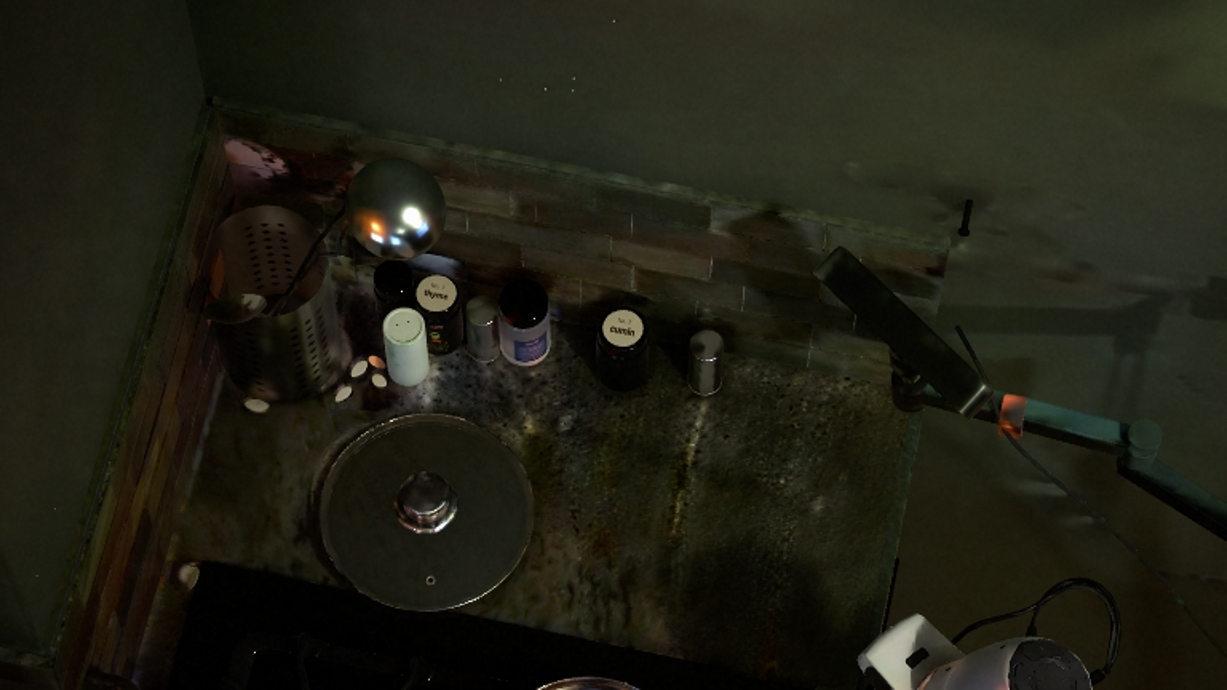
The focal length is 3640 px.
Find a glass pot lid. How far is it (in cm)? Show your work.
Location: (464, 492)
Endpoints: (319, 513), (535, 513)
Apparent size = 535 − 319 = 216 px
True size ≈ 19.3 cm
Distance = focal length × true size / apparent size = 3640 × 19.3 / 216 = 325.2 cm
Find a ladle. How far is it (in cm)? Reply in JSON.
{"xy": [397, 203], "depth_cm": 307.3}
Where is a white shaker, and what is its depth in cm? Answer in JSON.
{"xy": [414, 368], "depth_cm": 329.1}
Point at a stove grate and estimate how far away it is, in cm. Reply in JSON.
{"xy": [251, 642], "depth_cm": 318.8}
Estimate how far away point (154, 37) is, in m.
2.886
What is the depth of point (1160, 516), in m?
3.488
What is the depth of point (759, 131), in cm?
296.6
